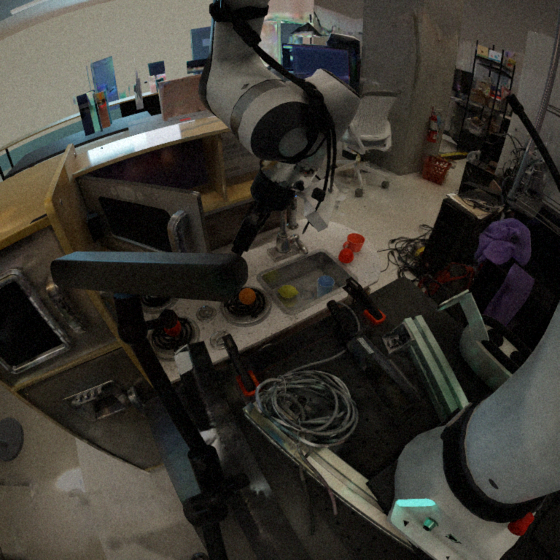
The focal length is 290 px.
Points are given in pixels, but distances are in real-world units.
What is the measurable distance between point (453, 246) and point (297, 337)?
4.064 ft

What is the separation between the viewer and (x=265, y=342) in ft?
2.262

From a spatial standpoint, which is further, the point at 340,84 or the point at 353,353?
the point at 353,353

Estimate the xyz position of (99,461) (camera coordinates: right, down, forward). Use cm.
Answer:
(-74.2, 74.5, 87.5)

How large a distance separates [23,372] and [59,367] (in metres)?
0.075

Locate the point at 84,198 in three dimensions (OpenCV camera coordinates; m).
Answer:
(-0.388, -0.162, 0.475)

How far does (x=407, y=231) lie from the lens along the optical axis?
2009mm

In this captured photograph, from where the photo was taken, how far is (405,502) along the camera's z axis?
0.753 feet

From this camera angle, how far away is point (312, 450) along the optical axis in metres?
0.321

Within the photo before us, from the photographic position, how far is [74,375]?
431 millimetres

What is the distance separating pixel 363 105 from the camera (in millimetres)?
1915

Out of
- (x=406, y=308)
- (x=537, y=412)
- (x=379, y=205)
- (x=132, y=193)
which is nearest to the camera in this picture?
(x=537, y=412)

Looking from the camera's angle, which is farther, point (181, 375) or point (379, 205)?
point (379, 205)

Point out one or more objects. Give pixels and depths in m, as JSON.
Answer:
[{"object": "white chair", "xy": [359, 141], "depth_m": 2.115}, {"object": "grey cable", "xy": [284, 381], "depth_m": 0.384}]

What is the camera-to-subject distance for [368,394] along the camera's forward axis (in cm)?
41.8

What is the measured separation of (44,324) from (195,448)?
32.8cm

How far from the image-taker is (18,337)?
0.324 meters

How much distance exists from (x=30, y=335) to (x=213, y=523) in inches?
15.10
